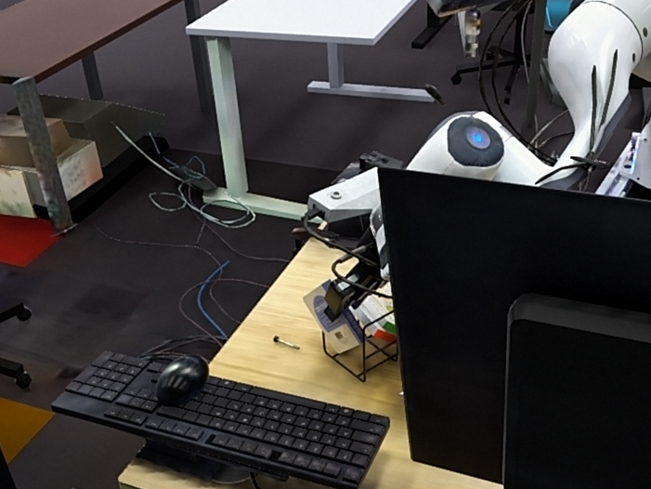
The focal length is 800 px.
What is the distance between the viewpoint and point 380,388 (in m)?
1.15

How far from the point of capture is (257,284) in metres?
2.65

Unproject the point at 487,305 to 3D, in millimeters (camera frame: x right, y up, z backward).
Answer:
(141, -53, -700)

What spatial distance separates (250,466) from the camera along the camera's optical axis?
3.136ft

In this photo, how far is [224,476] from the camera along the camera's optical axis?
1015mm

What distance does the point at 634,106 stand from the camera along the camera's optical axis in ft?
6.70

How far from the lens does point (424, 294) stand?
2.366ft

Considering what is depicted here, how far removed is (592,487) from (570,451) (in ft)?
0.19

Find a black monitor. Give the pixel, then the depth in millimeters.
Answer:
(505,317), 702 millimeters

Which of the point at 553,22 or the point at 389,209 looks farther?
the point at 553,22

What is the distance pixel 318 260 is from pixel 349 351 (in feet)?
0.87

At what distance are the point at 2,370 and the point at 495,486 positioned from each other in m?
1.76

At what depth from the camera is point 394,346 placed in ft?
4.01

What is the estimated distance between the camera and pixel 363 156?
144.1 centimetres

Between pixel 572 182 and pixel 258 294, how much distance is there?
1.81 meters

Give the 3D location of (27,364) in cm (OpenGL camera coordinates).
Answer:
(-91.3, -36.9, -242.8)

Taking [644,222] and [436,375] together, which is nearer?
[644,222]

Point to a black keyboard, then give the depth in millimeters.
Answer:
[335,450], 945 millimeters

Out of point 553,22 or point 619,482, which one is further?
point 553,22

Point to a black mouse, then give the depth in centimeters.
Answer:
(175,391), 102.1 centimeters
